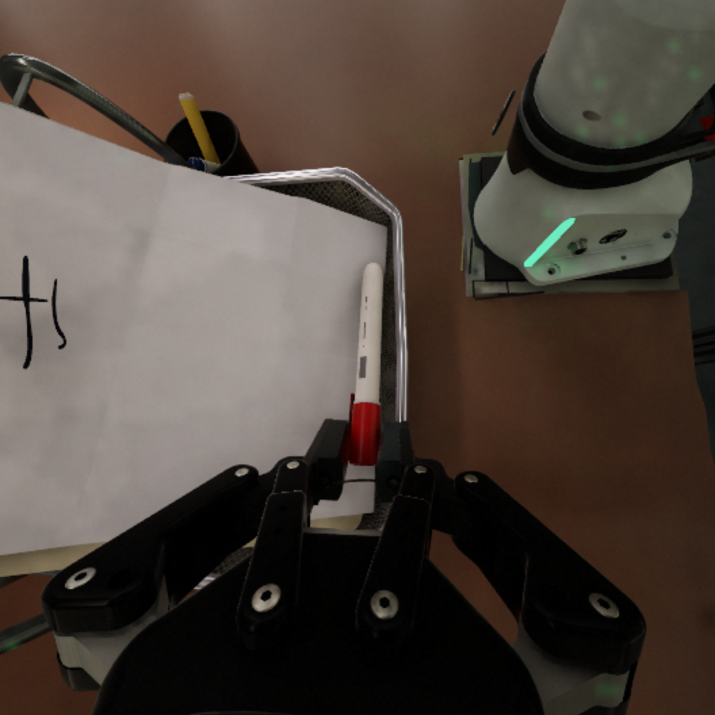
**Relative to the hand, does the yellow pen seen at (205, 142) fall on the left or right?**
left

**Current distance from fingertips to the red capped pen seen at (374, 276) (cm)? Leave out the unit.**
10.7

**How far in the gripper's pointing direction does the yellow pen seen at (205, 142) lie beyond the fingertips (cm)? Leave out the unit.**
21.3

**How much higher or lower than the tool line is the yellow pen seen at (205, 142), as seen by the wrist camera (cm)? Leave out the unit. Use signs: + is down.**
-25.8

